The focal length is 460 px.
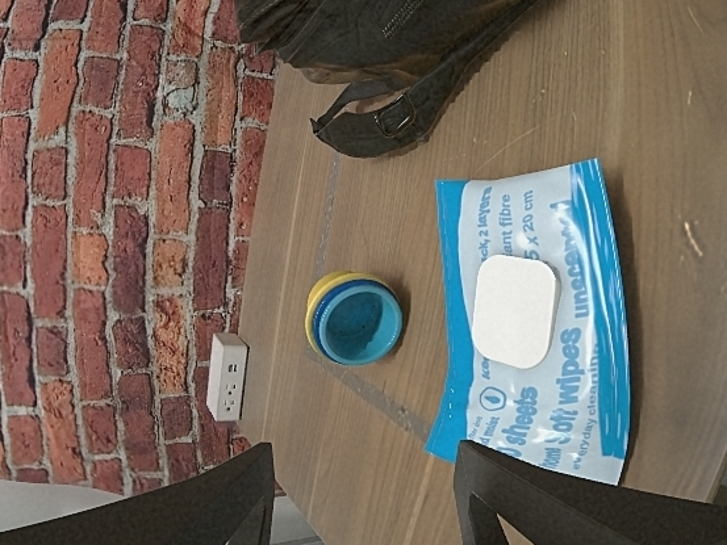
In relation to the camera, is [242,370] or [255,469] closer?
[255,469]

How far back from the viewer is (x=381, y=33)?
302mm

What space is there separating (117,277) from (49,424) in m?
0.284

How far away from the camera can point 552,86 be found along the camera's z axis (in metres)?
0.293

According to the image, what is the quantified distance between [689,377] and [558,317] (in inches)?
3.38

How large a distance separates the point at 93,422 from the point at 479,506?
2.560ft

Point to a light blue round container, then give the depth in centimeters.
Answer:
(375, 330), 43.0 centimeters

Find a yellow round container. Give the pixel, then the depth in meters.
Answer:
(317, 297), 0.385 meters

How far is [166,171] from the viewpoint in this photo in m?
0.690

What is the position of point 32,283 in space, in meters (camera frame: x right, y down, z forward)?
(-0.535, 0.018, 0.609)

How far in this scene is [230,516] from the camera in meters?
0.065

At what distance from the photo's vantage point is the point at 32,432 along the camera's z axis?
1.957ft

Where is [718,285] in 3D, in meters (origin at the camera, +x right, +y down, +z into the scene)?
(0.189, 0.007, 0.194)

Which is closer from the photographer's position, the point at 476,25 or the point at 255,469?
the point at 255,469

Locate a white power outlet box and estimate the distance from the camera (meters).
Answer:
(224, 372), 0.716 meters

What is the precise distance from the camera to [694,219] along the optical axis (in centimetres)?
20.8

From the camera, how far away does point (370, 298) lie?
43.6 centimetres

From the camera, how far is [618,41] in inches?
9.70

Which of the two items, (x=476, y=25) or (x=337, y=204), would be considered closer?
(x=476, y=25)

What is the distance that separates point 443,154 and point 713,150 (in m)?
0.230
